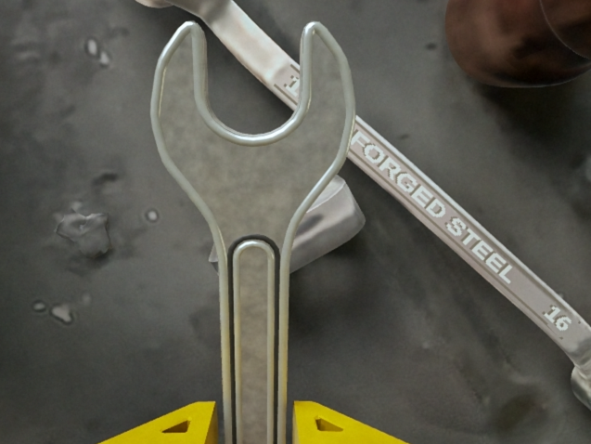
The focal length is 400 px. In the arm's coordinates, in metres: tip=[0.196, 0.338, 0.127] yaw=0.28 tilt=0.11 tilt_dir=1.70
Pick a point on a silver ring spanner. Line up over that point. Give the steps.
Silver ring spanner: pixel (417, 197)
Where the gripper would land: (256, 278)
Error right in the picture ~ 0.055 m
Error up in the picture ~ 0.037 m
Picture right, in the arm's axes = (cos(yaw), sin(yaw)) = (cos(0.28), sin(0.28)) = (0.961, 0.276)
Picture up, in the arm's axes = (-sin(yaw), cos(yaw)) = (-0.276, 0.961)
Move = error right * picture right + error up * picture up = 0.055 * (0.961, 0.276) + 0.037 * (-0.276, 0.961) = (0.043, 0.051) m
Goal = tip + move = (0.196, 0.338) + (0.043, 0.051) = (0.239, 0.389) m
Length of the move = sqrt(0.043**2 + 0.051**2) = 0.067 m
Lined up before the move (within 0.02 m)? 0.067 >= 0.02, so no
